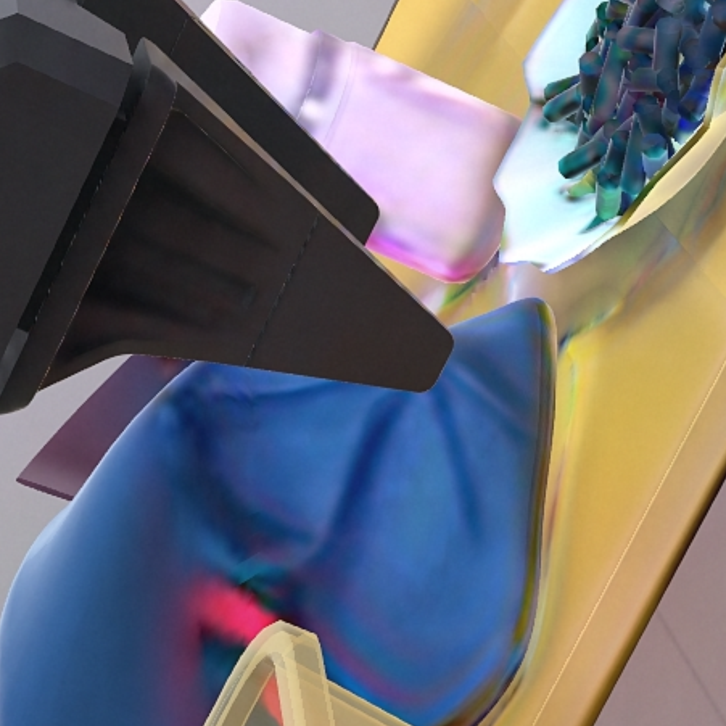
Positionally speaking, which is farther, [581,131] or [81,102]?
[581,131]

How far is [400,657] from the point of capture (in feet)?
2.701

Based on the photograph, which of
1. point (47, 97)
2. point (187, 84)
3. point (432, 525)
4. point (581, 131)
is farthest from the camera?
point (581, 131)

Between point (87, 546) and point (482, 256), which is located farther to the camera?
point (482, 256)

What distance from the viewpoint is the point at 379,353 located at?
1.542 ft

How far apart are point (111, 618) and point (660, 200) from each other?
20.3 centimetres

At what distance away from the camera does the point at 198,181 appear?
44.5cm

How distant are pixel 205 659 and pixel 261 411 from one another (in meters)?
0.079

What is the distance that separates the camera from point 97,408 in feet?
3.359

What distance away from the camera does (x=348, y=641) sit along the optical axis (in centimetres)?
82.0

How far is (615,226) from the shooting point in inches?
31.75

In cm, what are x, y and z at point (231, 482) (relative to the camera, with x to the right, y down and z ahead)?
(-3.8, 3.4, 82.5)

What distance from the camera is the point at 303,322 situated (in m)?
0.462

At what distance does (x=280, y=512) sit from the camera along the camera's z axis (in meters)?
0.826

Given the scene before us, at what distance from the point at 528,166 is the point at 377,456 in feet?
0.537

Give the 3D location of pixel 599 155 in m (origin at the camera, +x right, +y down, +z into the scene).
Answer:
(0.072, -0.063, 0.875)

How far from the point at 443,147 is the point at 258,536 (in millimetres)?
216

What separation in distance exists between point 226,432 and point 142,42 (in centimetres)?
38.1

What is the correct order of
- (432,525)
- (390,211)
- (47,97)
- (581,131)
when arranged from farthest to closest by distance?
1. (390,211)
2. (581,131)
3. (432,525)
4. (47,97)

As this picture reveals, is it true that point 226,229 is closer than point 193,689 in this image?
Yes

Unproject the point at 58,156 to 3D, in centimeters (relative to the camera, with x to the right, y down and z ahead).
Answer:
(-4.4, -3.0, 41.0)

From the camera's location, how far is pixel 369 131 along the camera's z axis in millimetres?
988
